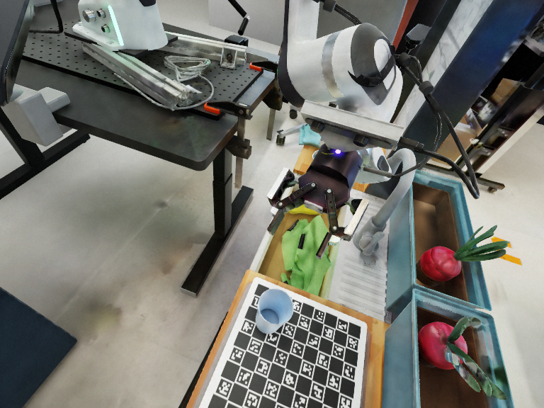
(1) If I'm looking through this camera, how far away is pixel (529, 256)?
A: 56.9 cm B: 89.6 cm C: 141.3 cm
Solution: C
(2) Camera distance of the grey faucet at (391, 200)?
A: 90.7 cm B: 47.6 cm C: 173.0 cm D: 24.9 cm
Solution: B
(3) Could you estimate how far the light blue cup at (276, 309) is from the camera?
A: 61.6 cm B: 40.7 cm C: 26.9 cm
Solution: B
(4) distance from pixel (161, 163) to the grey faucet at (391, 200)?
A: 254.6 cm B: 35.5 cm C: 68.5 cm D: 132.0 cm
Solution: D
(5) How far back from the lens is the red radish at (441, 263)?
A: 38.1 cm B: 13.4 cm C: 22.6 cm D: 64.4 cm
Solution: A
(6) What's the range from the camera to pixel (229, 44)?
A: 421.4 cm B: 236.9 cm C: 133.2 cm D: 74.9 cm
Solution: D
(7) Which object lies further away from the lens, pixel (161, 163) or pixel (220, 196)?
A: pixel (161, 163) B: pixel (220, 196)
Solution: A
